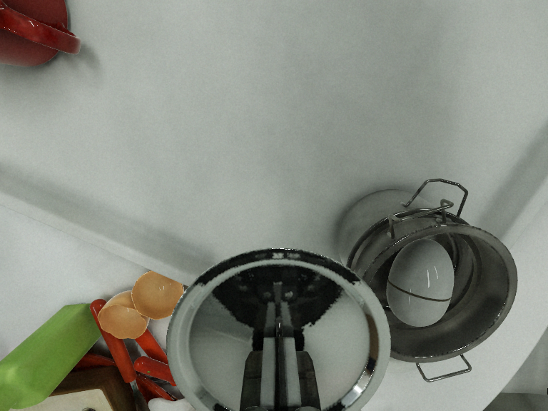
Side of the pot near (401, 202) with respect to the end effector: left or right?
right

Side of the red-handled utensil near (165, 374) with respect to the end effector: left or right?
left

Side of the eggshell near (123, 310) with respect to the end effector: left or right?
left

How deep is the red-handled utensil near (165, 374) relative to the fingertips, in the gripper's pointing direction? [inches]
approx. 5.5 inches

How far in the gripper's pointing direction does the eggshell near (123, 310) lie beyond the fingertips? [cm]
approx. 15.9 centimeters

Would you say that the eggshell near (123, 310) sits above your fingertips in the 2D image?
yes

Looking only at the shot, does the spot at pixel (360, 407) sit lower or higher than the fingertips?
lower

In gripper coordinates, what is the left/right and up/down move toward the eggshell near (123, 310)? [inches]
6.0 inches left, 3.2 inches down

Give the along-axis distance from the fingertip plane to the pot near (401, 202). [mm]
approx. 99 millimeters

